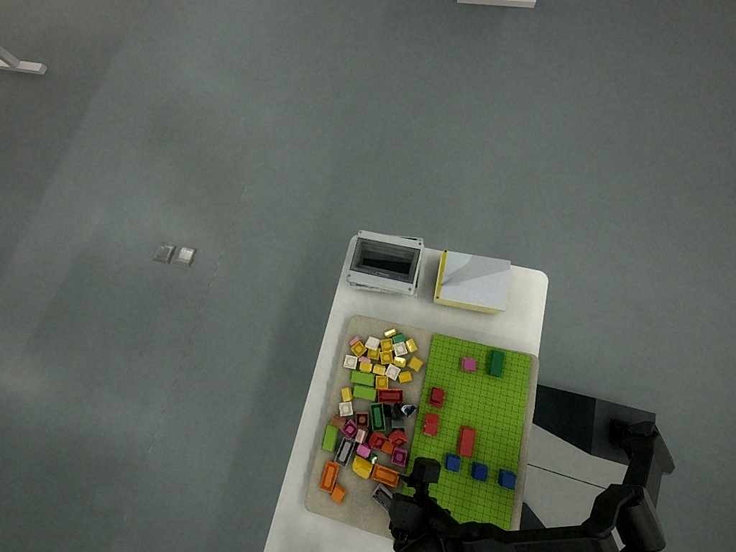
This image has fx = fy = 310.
Question: The cardboard box at (481, 282) less wide than 40 centimetres?
Answer: Yes

